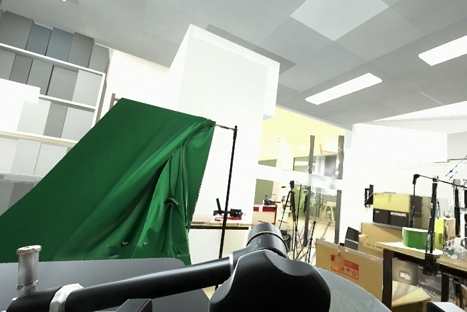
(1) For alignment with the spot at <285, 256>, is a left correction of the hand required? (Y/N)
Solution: N
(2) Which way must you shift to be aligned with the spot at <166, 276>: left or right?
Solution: Hmm, left.
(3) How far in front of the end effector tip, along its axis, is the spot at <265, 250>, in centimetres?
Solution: 5 centimetres forward.
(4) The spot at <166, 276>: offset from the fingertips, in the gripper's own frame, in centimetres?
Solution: Shift 8 centimetres left, 3 centimetres down and 11 centimetres forward.
